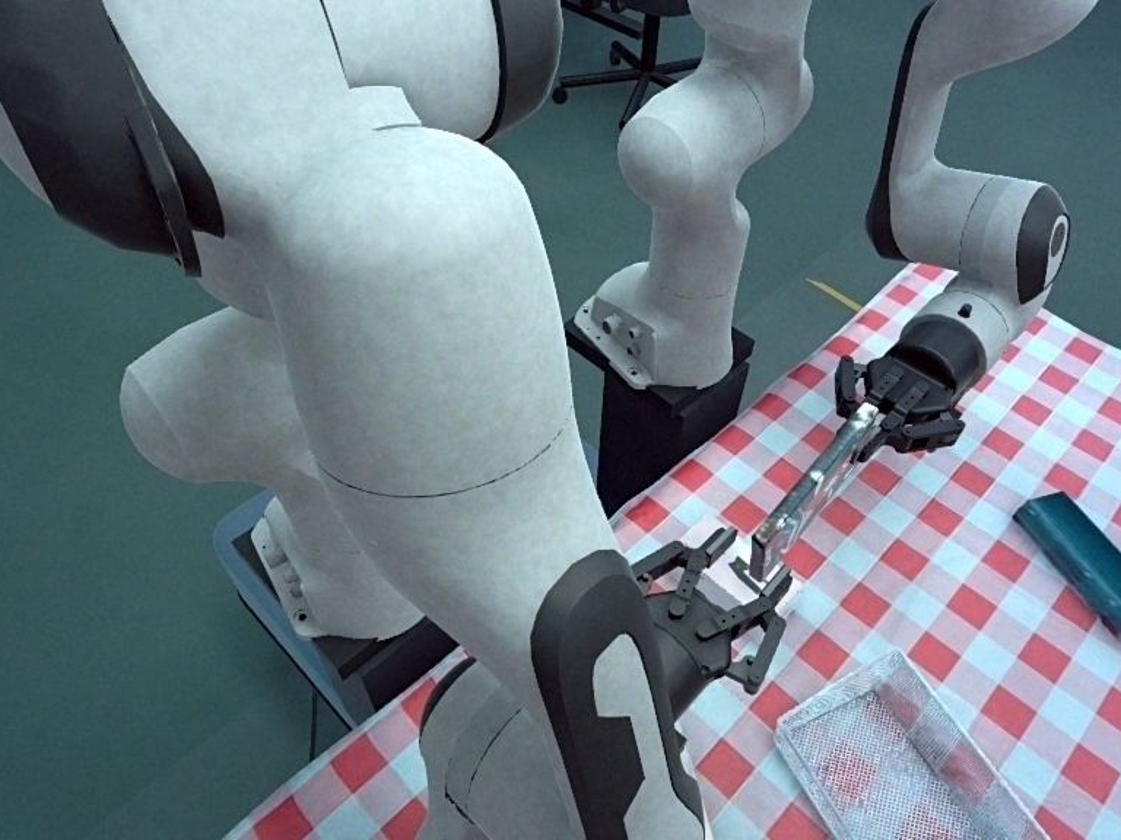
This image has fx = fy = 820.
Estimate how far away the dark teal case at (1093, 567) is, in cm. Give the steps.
Real size ≈ 6.6 cm
Edges: (1071, 589), (1116, 547)
Apparent size = √((1116 − 1071)² + (589 − 547)²) = 62 px
Distance = focal length × real size ÷ apparent size = 820 × 6.6 ÷ 62 = 87.3 cm
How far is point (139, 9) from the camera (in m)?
0.252
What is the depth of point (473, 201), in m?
0.260
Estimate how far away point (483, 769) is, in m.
0.452
